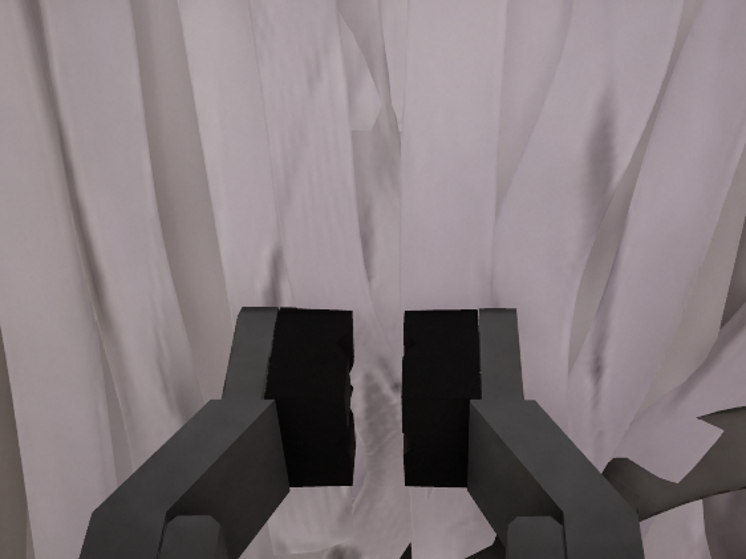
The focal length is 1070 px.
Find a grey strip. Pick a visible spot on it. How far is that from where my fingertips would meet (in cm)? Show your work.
Where the fingertips would meet: at (381, 333), depth: about 14.5 cm
Grey strip: at (740, 450), depth: about 15.2 cm
Forward = object depth - fingertip depth = 15.2 - 14.5 = 0.7 cm
Right of the fingertips: about 5.1 cm
Down from the fingertips: about 1.7 cm
Distance = sqrt(forward^2 + right^2 + down^2) = sqrt(0.7^2 + 5.1^2 + 1.7^2) = 5.4 cm
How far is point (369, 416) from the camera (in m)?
0.141
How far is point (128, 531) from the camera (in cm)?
11.0
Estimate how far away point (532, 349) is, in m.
0.140
